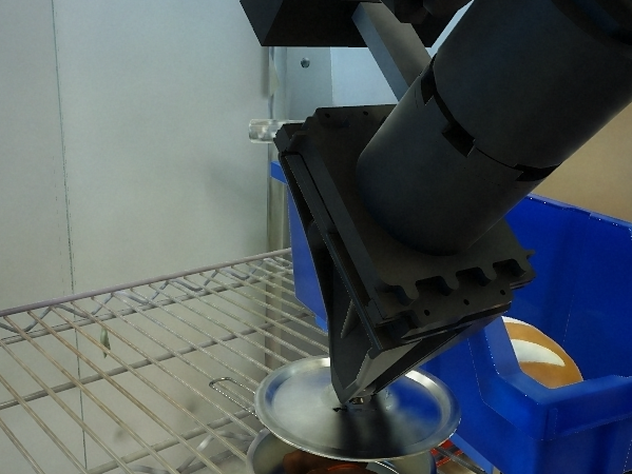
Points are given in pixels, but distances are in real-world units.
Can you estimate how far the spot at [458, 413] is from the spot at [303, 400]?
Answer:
2.9 inches
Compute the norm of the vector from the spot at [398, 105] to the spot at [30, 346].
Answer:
47.6 inches
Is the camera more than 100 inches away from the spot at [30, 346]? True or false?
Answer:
false
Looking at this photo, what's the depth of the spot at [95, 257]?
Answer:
52.4 inches
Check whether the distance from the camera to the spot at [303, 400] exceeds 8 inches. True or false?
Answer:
true
